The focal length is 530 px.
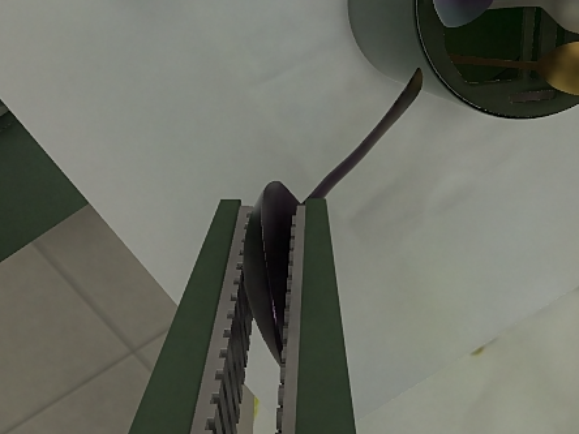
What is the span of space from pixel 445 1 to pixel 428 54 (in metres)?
0.049

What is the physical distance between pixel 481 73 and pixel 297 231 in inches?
14.84

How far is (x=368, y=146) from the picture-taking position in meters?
0.176

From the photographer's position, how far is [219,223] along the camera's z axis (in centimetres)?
11.7

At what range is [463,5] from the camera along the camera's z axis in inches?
9.59

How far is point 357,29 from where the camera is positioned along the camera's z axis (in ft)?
1.483

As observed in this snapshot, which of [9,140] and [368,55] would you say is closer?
[368,55]

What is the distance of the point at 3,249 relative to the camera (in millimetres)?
995

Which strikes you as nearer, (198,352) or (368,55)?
(198,352)

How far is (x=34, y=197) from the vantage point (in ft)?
3.159

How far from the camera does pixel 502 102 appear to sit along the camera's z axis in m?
0.312

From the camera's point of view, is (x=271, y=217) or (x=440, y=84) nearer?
(x=271, y=217)

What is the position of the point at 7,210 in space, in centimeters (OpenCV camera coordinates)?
(-49.2, -1.3, 97.0)

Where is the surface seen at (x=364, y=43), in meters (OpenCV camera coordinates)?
(0.065, -0.150, 0.451)

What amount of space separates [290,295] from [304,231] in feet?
0.056

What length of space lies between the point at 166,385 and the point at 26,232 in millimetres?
1004

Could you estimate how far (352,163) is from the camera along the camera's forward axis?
0.538 feet
